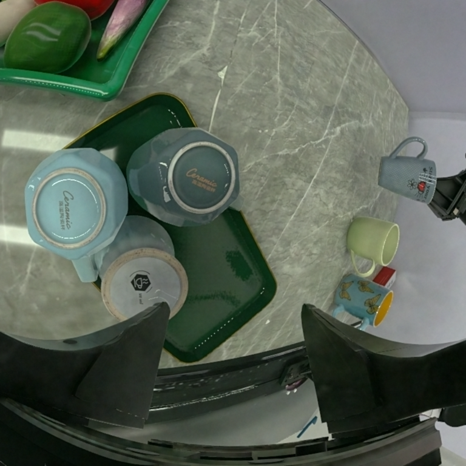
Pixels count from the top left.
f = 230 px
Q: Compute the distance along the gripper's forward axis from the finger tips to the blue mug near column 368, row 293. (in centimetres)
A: 16.1 cm.
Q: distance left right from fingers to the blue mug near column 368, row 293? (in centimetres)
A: Right: 27.3 cm.
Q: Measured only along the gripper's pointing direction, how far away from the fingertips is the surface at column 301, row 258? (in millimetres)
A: 194 mm.
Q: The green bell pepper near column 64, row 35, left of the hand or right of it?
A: Left.
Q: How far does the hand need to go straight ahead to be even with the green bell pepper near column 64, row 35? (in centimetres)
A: 10.0 cm.
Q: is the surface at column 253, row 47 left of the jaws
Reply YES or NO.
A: NO.
